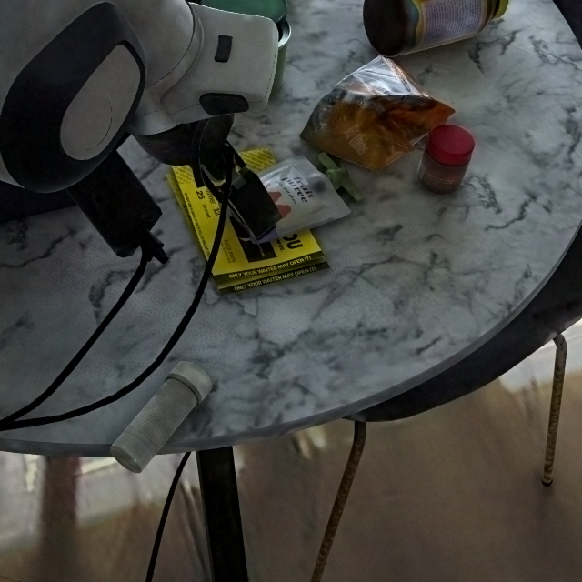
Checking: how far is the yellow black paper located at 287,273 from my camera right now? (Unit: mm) Close to 775 mm.
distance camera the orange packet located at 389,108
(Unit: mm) The depth is 839 mm.
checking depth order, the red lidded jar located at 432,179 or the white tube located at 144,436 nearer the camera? The white tube, I think.
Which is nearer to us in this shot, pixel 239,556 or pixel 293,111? The nearer one is pixel 293,111.
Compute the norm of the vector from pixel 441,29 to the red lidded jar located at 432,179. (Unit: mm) It's about 214 mm.
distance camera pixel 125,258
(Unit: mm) It's roughly 766 mm from the lens.
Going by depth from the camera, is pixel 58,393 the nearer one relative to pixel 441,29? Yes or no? Yes.
